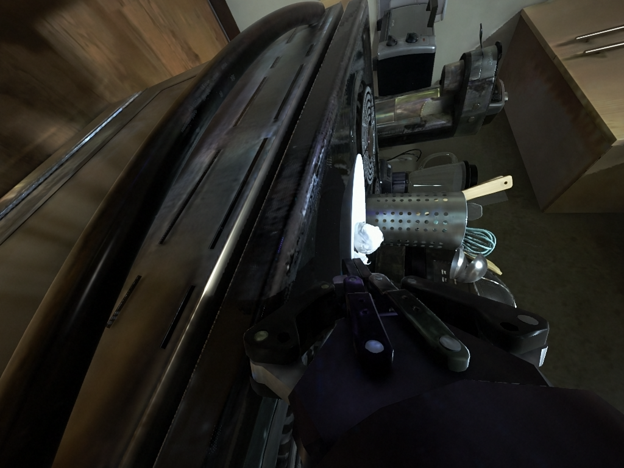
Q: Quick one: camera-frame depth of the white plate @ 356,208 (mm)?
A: 328mm
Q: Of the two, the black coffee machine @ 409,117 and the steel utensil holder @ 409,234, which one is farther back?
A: the black coffee machine
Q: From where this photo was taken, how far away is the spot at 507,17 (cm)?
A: 89.0cm
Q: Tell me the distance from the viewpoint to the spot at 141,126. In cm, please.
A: 39.6cm
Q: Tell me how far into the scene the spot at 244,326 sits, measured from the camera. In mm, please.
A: 108mm
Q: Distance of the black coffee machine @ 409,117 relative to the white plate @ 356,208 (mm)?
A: 436mm
